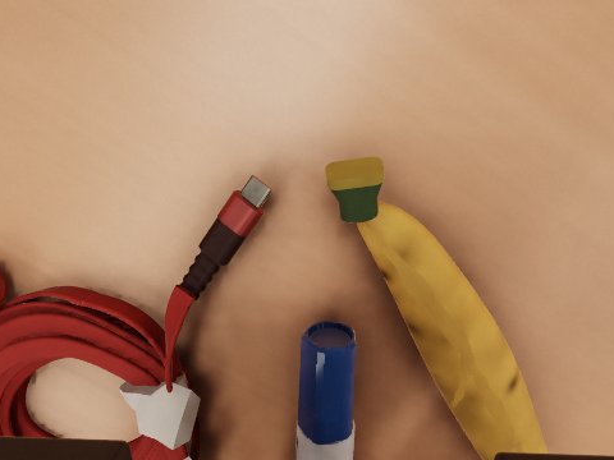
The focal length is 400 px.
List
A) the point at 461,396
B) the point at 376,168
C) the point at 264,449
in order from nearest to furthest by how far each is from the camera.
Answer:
the point at 376,168 < the point at 461,396 < the point at 264,449

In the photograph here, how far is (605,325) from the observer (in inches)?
4.58

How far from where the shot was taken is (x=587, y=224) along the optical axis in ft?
0.354

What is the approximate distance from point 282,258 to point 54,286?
72 millimetres

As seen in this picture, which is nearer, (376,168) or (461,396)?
(376,168)

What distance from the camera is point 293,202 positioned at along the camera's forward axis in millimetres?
113

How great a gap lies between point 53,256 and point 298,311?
0.076 meters

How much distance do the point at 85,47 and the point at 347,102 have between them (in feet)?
0.228

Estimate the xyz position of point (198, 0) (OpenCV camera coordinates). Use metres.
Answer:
(-0.027, -0.057, 0.100)

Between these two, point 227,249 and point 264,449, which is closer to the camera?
point 227,249

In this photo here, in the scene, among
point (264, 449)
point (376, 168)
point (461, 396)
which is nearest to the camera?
point (376, 168)

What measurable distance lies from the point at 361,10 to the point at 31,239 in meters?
0.114

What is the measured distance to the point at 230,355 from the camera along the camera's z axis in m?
0.129

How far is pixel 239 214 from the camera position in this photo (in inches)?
4.09

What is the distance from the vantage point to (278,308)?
0.123 metres

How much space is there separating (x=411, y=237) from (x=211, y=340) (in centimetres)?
7.3

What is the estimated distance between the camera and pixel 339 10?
98 millimetres

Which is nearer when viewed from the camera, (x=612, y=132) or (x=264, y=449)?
(x=612, y=132)

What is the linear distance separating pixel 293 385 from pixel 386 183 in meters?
0.073

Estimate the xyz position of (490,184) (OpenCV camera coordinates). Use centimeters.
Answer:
(5.1, -1.3, 10.7)

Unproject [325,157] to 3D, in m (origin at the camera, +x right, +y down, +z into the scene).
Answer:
(0.005, -0.020, 0.108)

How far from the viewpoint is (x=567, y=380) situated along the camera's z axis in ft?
0.403

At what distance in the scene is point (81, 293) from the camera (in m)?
0.119
